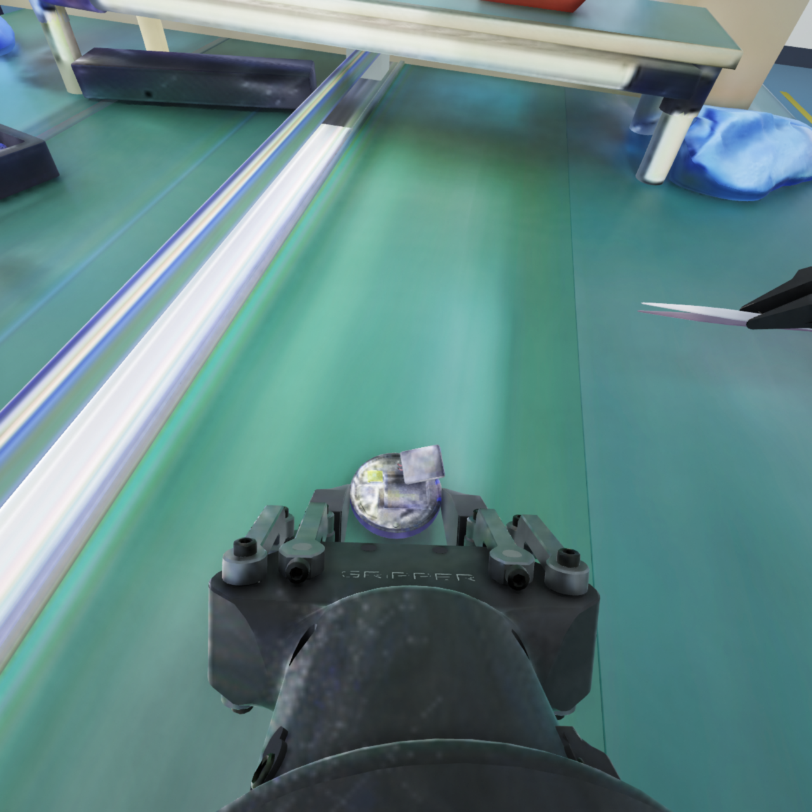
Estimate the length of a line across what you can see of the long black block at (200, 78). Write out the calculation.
Physical span ≈ 25.7 cm
Edge pixels: (73, 72), (316, 84)
Apparent span = √((316 - 73)² + (84 - 72)²) = 243 px
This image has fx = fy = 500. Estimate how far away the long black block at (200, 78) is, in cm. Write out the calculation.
Depth = focal length · physical span / apparent span = 500 · 25.7 / 243 = 52.9 cm
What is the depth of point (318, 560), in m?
0.119
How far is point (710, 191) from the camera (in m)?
0.501
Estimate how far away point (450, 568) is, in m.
0.129
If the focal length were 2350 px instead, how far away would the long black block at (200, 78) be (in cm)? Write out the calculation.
Depth = focal length · physical span / apparent span = 2350 · 25.7 / 243 = 248.5 cm
